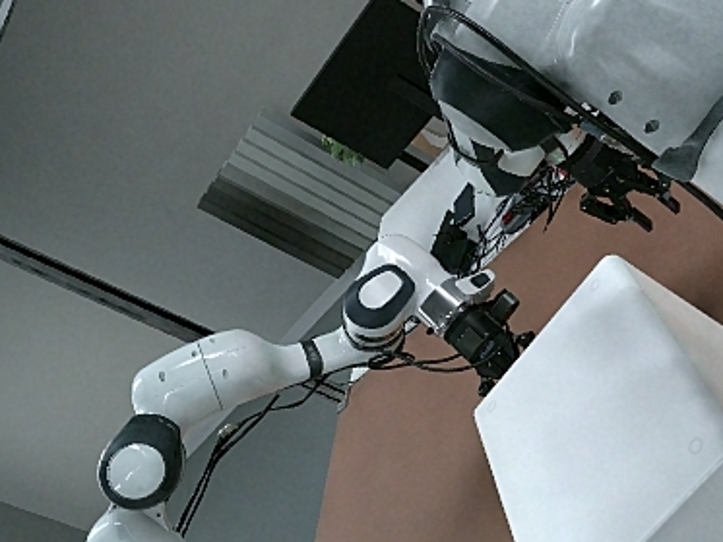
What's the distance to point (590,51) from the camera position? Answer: Around 0.52 m.
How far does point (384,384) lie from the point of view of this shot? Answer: Point (384,384) sits about 2.23 m away.
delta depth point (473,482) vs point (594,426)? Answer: Something like 0.74 m.
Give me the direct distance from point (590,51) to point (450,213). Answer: That's roughly 1.82 m.
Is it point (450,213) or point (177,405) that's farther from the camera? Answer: The more distant is point (450,213).
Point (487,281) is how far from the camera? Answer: Point (487,281) sits about 1.32 m away.
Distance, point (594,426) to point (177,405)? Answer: Roughly 0.60 m.
